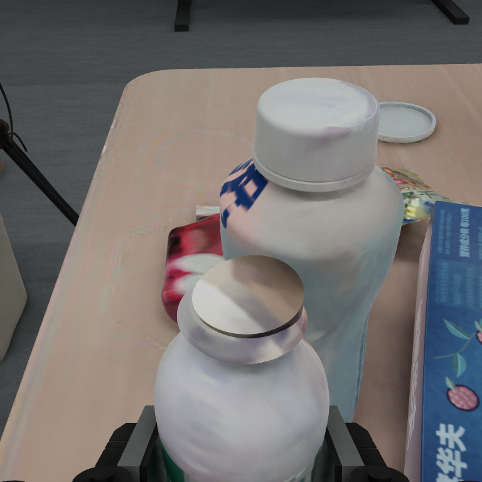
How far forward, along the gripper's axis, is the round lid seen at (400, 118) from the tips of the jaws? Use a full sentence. Looking down the gripper's axis, the fingertips are behind the round lid by 37.8 cm.
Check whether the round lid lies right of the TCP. yes
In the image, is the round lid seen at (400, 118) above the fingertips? Yes.
